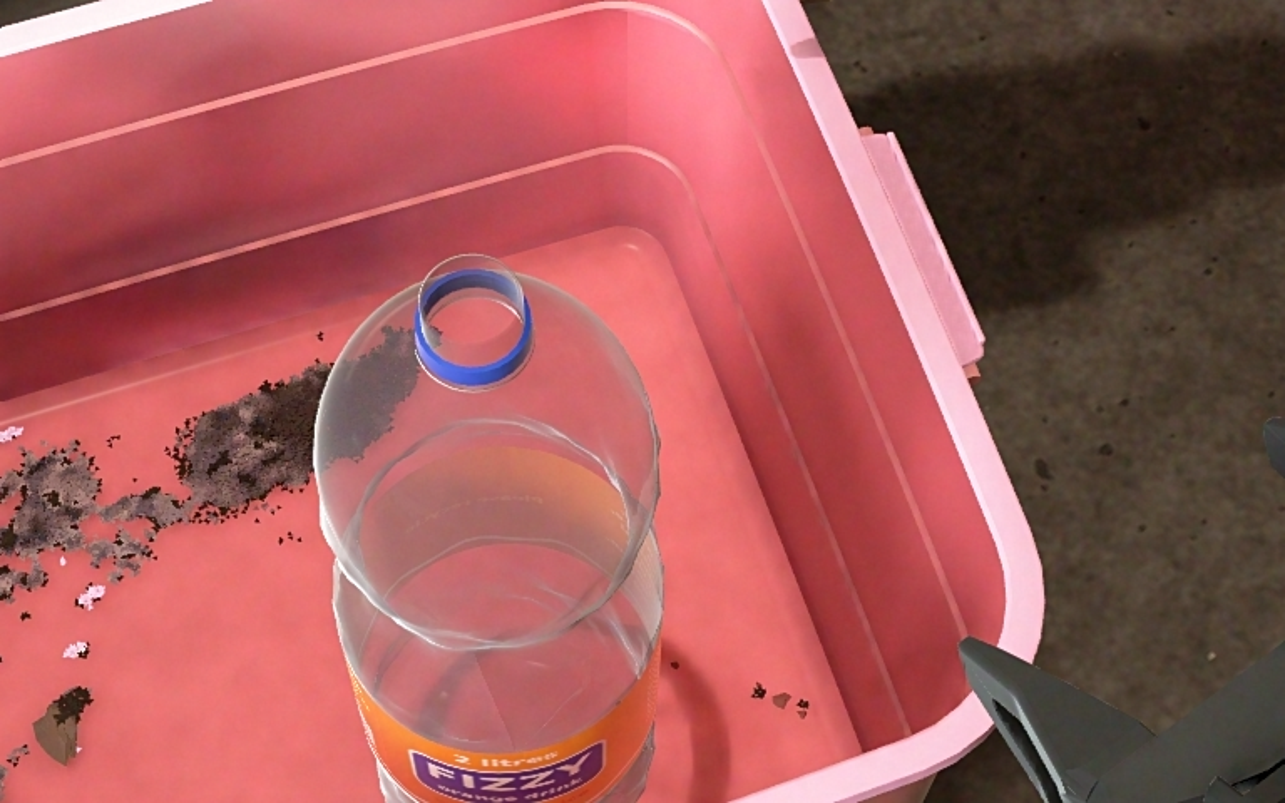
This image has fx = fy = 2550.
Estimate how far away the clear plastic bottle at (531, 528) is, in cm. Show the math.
Real size ≈ 9.2 cm
Edges: (324, 534), (653, 525)
Apparent size = √((653 − 324)² + (534 − 525)²) = 329 px
Depth = focal length × real size / apparent size = 2550 × 9.2 / 329 = 71.3 cm
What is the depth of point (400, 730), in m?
0.804
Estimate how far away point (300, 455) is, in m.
1.021
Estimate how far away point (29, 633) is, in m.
0.992
